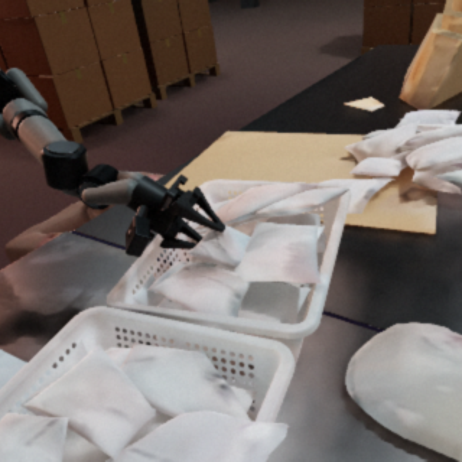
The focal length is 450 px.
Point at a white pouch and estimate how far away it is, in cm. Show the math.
Pixel: (214, 246)
Edges: (202, 238), (243, 253)
Size in the image = sqrt((243 - 202)**2 + (253 - 238)**2) = 44 px
Physical size ~ 6.7 cm
Depth = focal length * physical size / size in the image = 450 * 6.7 / 44 = 68.5 cm
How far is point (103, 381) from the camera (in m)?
0.49
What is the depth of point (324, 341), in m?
0.68
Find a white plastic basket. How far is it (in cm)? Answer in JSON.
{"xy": [104, 324], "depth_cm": 61.5}
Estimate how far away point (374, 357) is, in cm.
59.1
